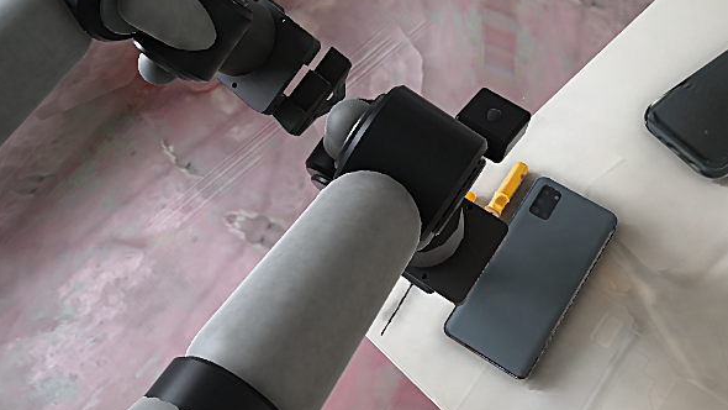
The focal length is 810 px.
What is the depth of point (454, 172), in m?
0.383
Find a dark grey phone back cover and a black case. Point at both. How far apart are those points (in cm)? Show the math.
Dark grey phone back cover: at (525, 290), depth ~ 64.3 cm
Black case: at (718, 119), depth ~ 68.9 cm
Gap across the image ~ 22.4 cm
Depth gap = 68.9 - 64.3 = 4.6 cm
Straight-line distance = sqrt(gap across the image**2 + depth gap**2) = sqrt(22.4**2 + 4.6**2) = 22.9 cm
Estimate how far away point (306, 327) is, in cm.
32.8
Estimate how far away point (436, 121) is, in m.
0.394
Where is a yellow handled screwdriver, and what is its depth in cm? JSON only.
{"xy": [510, 180], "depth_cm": 68.6}
